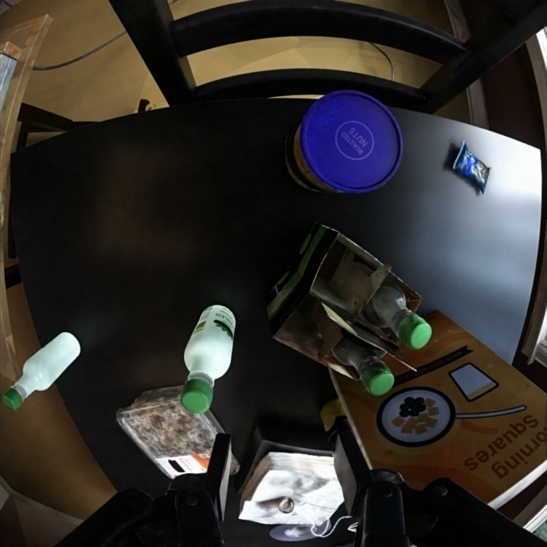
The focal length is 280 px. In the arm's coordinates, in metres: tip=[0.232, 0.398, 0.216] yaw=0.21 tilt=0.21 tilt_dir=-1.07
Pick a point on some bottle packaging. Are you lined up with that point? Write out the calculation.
Bottle packaging: pixel (305, 313)
Spot straight below the gripper: (265, 287)
Error right in the image ≈ 0.050 m
Error up in the image ≈ -0.032 m
Image right, in the arm's axes = (cos(yaw), sin(yaw)) = (cos(0.21), sin(0.21)) = (0.978, 0.208)
Image up, in the arm's axes = (-sin(yaw), cos(yaw)) = (-0.208, 0.978)
Move = error right · image right + error up · image up = 0.050 · (0.978, 0.208) + (-0.032) · (-0.208, 0.978) = (0.056, -0.021) m
Goal = tip + move = (0.232, 0.398) + (0.056, -0.021) = (0.288, 0.377) m
Distance to move = √(0.056² + (-0.021)²) = 0.060 m
Lined up (within 0.02 m)? 0.060 ≥ 0.02, so no
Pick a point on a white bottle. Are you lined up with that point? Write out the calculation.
White bottle: pixel (219, 323)
Spot straight below the gripper: (265, 287)
Error right in the image ≈ -0.053 m
Error up in the image ≈ -0.022 m
Image right, in the arm's axes = (cos(yaw), sin(yaw)) = (cos(0.21), sin(0.21)) = (0.978, 0.208)
Image up, in the arm's axes = (-sin(yaw), cos(yaw)) = (-0.208, 0.978)
Move = error right · image right + error up · image up = -0.053 · (0.978, 0.208) + (-0.022) · (-0.208, 0.978) = (-0.047, -0.033) m
Goal = tip + move = (0.232, 0.398) + (-0.047, -0.033) = (0.185, 0.365) m
Distance to move = √((-0.047)² + (-0.033)²) = 0.057 m
Lined up (within 0.02 m)? 0.057 ≥ 0.02, so no
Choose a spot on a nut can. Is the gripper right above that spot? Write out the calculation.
Nut can: pixel (361, 160)
Spot straight below the gripper: (265, 287)
Error right in the image ≈ 0.073 m
Error up in the image ≈ 0.144 m
Image right, in the arm's axes = (cos(yaw), sin(yaw)) = (cos(0.21), sin(0.21)) = (0.978, 0.208)
Image up, in the arm's axes = (-sin(yaw), cos(yaw)) = (-0.208, 0.978)
Move = error right · image right + error up · image up = 0.073 · (0.978, 0.208) + 0.144 · (-0.208, 0.978) = (0.041, 0.156) m
Goal = tip + move = (0.232, 0.398) + (0.041, 0.156) = (0.273, 0.554) m
Distance to move = √(0.041² + 0.156²) = 0.161 m
Lined up (within 0.02 m)? 0.161 ≥ 0.02, so no
